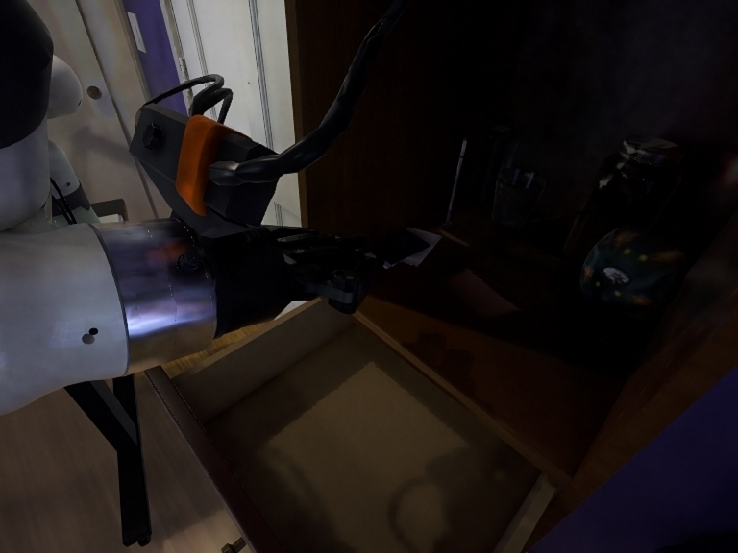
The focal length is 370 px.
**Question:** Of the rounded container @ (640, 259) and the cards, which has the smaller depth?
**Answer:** The rounded container sits closer.

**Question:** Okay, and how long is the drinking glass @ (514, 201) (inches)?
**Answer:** It measures roughly 3.7 inches.

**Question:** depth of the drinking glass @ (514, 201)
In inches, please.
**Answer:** Its depth is about 21.9 inches.

